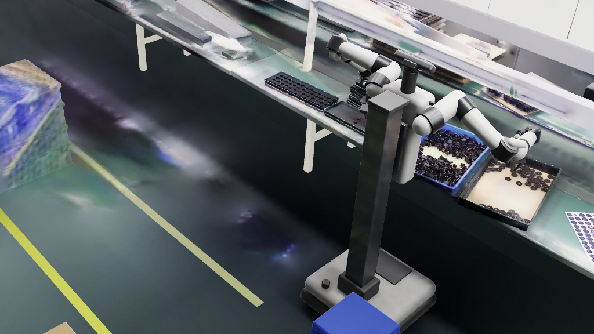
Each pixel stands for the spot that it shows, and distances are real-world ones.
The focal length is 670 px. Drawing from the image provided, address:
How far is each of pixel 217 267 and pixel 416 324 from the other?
1059 millimetres

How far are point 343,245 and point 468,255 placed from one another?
2.279 ft

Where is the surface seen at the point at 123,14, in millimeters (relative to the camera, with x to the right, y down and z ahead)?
(-1114, -980, 4323)

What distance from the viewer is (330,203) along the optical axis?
4020mm

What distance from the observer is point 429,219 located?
3.95m

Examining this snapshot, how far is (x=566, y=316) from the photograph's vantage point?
11.108 ft

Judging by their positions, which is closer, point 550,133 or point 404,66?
point 404,66

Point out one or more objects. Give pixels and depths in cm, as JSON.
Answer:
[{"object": "blue bin", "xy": [438, 185], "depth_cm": 295.1}, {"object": "black ring tray", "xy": [497, 196], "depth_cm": 292.9}, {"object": "dark grey tray", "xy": [344, 110], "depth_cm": 342.9}]

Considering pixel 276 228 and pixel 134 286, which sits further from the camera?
pixel 276 228

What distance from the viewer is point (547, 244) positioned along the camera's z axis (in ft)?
8.84

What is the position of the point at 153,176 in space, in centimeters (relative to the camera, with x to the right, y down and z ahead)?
(-88.5, 5.9, 413.9)

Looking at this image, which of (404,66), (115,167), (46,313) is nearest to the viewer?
(404,66)

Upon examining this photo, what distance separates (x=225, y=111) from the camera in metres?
4.82

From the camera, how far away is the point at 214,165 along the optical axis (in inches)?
168.15

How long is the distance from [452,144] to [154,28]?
2.02 meters

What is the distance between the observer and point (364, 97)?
326.4 cm

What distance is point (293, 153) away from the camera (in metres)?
4.43

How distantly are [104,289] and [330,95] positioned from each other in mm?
1514
